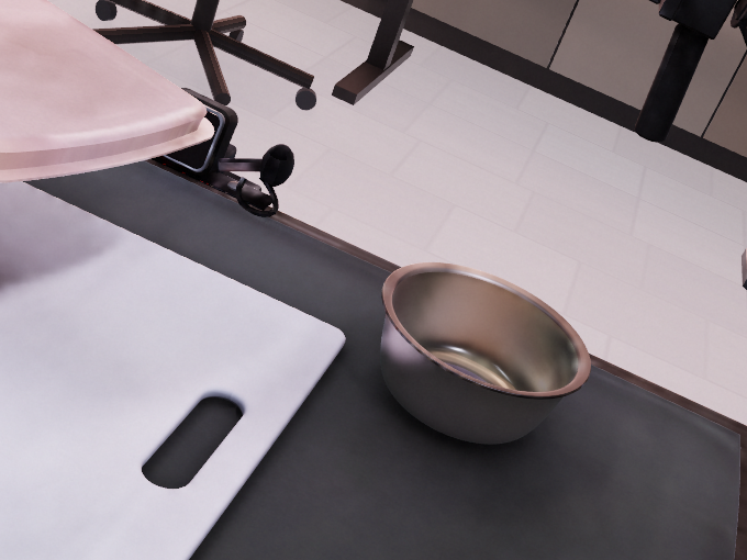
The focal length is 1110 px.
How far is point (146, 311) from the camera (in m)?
0.578
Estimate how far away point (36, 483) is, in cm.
45.0
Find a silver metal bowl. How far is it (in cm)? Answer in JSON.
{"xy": [455, 367], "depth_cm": 65.1}
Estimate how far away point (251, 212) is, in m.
0.723
